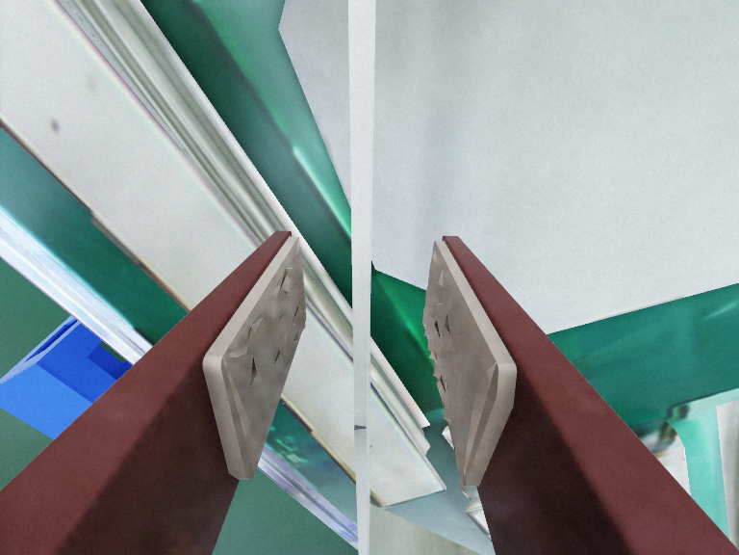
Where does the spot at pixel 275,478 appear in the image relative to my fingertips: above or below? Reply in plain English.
In the image, the spot at pixel 275,478 is below the fingertips.
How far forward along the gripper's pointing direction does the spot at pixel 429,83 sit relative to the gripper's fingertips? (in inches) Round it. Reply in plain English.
Roughly 5 inches ahead of the tips.
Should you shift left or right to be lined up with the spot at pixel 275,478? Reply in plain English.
The answer is left.
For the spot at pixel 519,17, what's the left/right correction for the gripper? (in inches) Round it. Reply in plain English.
3 inches right.
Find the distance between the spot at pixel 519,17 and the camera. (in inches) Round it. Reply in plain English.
About 6 inches from the camera.
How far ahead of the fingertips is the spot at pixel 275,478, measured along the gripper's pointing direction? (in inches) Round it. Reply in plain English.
5 inches ahead.
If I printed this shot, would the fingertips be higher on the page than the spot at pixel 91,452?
Yes.
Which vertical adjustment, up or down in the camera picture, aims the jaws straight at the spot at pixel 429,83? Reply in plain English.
Shift up.
